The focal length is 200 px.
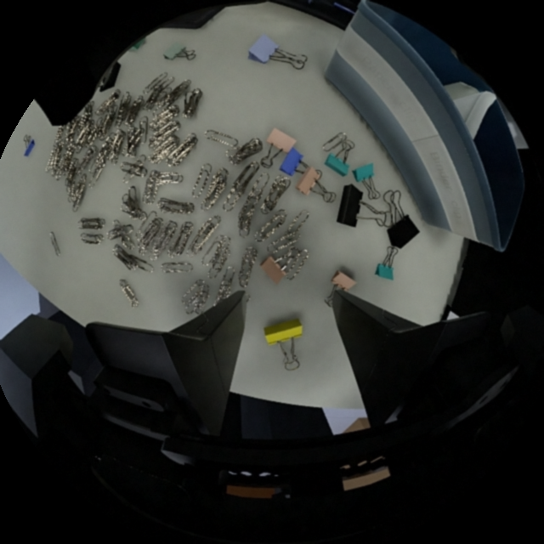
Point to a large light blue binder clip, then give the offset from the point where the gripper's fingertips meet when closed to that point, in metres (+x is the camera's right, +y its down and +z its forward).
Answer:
(257, 49), offset (-0.023, -0.213, -0.009)

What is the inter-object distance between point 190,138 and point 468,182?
20.8cm

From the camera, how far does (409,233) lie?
0.165 metres

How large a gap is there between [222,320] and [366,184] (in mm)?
161

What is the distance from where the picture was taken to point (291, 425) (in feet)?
0.991

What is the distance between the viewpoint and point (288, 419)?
1.033ft

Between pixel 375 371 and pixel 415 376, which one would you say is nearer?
pixel 415 376

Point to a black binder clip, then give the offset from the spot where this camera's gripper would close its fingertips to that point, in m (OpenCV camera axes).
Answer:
(404, 236), offset (0.118, -0.049, 0.055)

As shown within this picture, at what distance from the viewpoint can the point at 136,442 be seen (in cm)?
2.9

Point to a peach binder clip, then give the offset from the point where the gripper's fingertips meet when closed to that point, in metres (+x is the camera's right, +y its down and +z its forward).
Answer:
(272, 269), offset (-0.010, -0.017, 0.052)

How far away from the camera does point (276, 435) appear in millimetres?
268

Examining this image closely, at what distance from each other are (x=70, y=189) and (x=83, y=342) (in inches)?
10.67

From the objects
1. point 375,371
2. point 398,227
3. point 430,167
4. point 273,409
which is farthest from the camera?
point 273,409

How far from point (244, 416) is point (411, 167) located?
0.550 m

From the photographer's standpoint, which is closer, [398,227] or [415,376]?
[415,376]

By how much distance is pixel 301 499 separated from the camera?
0.036 ft

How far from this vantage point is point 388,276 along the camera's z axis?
0.178 m

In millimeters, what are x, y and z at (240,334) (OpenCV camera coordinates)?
(-15, 29, 92)

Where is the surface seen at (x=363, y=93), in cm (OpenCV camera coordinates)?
(7.4, -14.5, 10.8)

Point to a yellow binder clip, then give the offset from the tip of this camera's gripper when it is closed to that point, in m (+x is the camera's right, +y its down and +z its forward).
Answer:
[276, 335], offset (-0.006, 0.041, 0.063)

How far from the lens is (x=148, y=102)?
0.109 m
